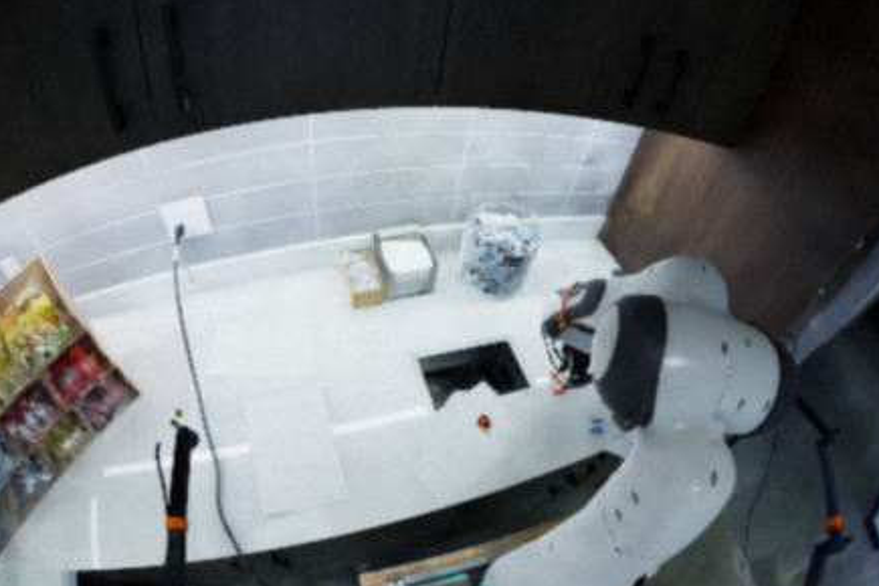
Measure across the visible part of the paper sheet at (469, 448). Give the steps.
Actual size ≈ 17.8 cm
Opposite edges: (438, 410), (487, 470)
Size in pixels = sqrt((487 - 438)^2 + (470 - 410)^2) = 77 px
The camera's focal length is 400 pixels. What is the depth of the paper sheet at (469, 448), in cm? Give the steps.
Distance = focal length * actual size / size in pixels = 400 * 17.8 / 77 = 92.5 cm
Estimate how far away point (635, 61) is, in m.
0.544
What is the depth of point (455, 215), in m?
1.165
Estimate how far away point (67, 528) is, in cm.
57.2
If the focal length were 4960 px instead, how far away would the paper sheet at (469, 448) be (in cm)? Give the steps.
Distance = focal length * actual size / size in pixels = 4960 * 17.8 / 77 = 1146.6 cm
